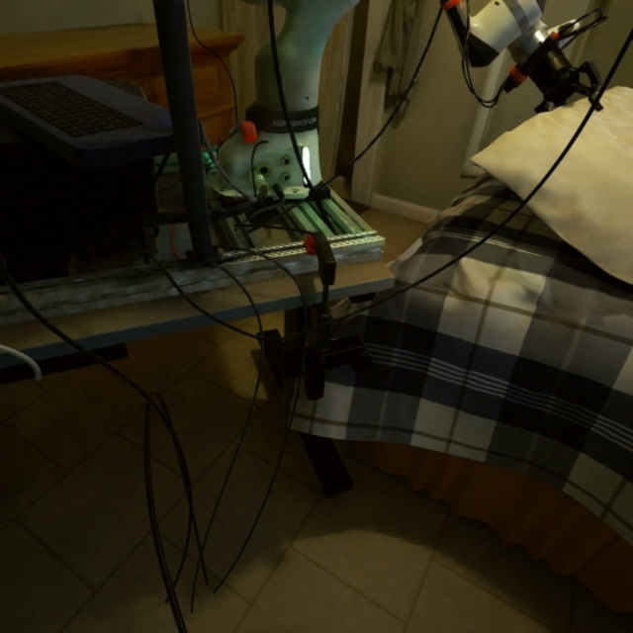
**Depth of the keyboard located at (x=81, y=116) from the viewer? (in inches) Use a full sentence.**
Seen from the camera, the keyboard located at (x=81, y=116) lies at a depth of 22.8 inches.

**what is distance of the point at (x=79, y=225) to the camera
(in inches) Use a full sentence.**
The distance from the camera to the point at (x=79, y=225) comes out to 26.3 inches.

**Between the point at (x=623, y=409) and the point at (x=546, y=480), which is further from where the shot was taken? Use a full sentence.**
Of the point at (x=546, y=480) and the point at (x=623, y=409), the one with the larger depth is the point at (x=546, y=480).

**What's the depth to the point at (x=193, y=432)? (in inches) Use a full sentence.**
The depth at the point at (x=193, y=432) is 51.7 inches.

